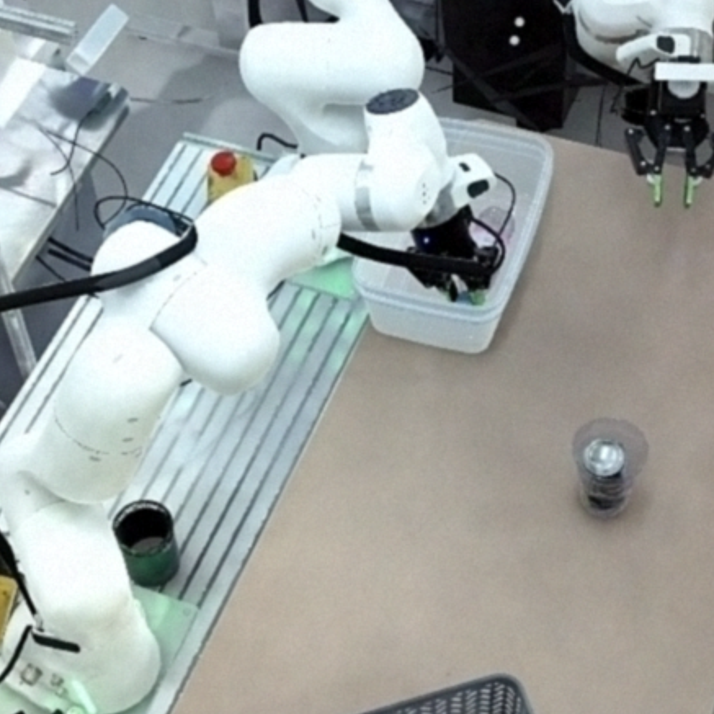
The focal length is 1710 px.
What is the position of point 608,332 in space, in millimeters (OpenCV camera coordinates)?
(348, -34, 2375)

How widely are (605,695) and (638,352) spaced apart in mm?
521

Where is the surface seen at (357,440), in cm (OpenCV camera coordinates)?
(0.0, 11.1, 228.4)

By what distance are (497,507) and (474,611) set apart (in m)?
0.16

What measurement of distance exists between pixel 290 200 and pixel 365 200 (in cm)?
25.6

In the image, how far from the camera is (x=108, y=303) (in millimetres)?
1800

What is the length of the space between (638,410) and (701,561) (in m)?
0.24

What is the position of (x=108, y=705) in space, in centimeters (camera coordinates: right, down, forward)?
(-31.6, 44.3, 216.5)

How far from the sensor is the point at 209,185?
2.68 m

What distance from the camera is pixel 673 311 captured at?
2393 millimetres

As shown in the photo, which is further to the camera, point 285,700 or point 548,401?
point 548,401

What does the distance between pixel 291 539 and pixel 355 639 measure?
0.547ft

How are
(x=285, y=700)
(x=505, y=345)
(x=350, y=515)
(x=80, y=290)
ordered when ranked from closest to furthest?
1. (x=80, y=290)
2. (x=285, y=700)
3. (x=350, y=515)
4. (x=505, y=345)

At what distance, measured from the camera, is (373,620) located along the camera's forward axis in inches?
83.39

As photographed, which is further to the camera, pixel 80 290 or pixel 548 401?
pixel 548 401

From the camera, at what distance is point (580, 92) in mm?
3881

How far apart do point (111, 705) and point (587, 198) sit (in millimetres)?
1005

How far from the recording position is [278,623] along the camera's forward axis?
2.12m

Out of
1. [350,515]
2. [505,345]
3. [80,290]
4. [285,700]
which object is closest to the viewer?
[80,290]

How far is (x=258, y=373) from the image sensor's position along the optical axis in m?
1.78

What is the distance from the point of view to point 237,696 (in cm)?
206.2

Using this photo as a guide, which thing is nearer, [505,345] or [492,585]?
[492,585]

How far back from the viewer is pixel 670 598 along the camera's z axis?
6.950 ft
